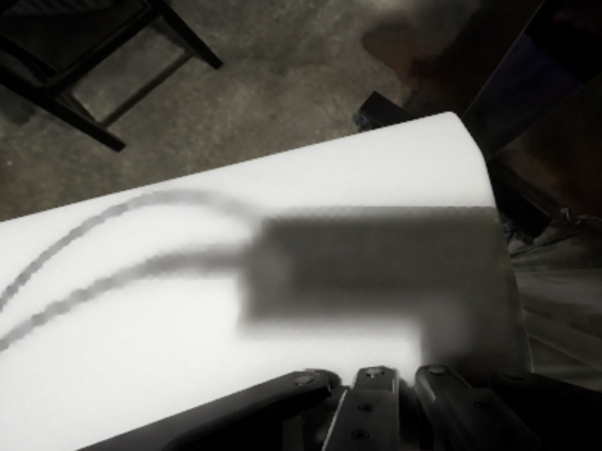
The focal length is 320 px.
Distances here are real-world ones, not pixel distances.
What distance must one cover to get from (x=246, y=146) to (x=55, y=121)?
63.2 centimetres

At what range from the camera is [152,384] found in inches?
4.44

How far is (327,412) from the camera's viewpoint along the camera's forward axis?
80 mm

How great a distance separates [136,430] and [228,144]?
1084 millimetres

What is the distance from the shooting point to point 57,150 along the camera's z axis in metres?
1.221

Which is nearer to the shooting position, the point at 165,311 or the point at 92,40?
the point at 165,311

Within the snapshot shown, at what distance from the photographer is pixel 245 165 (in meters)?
0.166

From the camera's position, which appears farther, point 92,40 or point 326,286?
point 92,40

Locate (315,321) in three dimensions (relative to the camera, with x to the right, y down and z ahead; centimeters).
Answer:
(0.7, 3.1, 10.7)

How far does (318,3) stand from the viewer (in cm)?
106.6

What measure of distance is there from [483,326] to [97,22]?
1.546 m

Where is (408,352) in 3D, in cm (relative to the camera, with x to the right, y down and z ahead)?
(3.4, 3.8, 9.2)

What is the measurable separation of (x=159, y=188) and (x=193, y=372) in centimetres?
9.5

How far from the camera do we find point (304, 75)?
1.054m

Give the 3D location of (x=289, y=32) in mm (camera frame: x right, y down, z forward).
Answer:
(-17, -668, 1080)

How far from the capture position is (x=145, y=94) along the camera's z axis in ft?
3.850

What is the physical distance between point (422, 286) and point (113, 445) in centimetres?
8.2

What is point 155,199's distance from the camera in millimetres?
169

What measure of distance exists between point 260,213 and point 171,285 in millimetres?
41

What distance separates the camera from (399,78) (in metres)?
0.978
